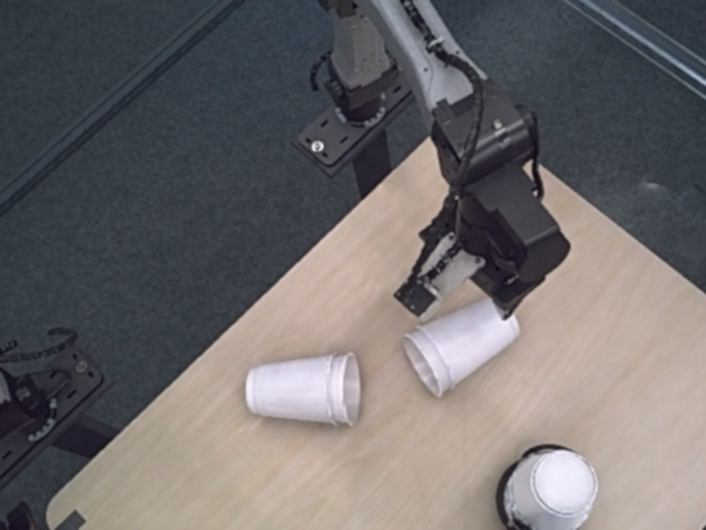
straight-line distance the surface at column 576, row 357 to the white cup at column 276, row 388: 38 cm
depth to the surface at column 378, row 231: 118 cm
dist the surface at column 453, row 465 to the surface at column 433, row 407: 8 cm
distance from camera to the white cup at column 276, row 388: 105 cm
